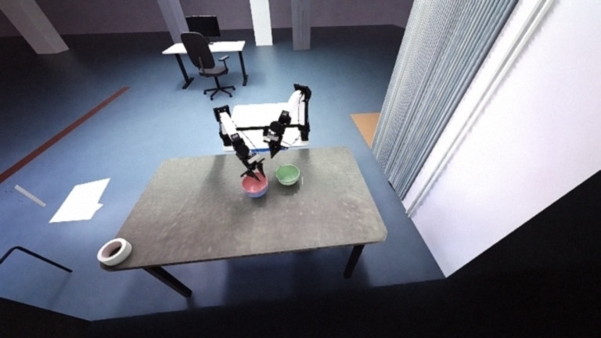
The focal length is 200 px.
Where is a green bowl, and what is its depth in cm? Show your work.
Pixel: (293, 174)
Edge pixels: (275, 174), (299, 174)
Apparent size = 299 - 275 = 24 px
Actual size ≈ 15.2 cm
Distance from the camera = focal length × actual size / apparent size = 200 × 15.2 / 24 = 126.7 cm
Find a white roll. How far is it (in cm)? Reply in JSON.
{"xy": [119, 255], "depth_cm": 88.3}
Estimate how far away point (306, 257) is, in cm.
164.5
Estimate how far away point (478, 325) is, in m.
1.308
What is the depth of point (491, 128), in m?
1.100
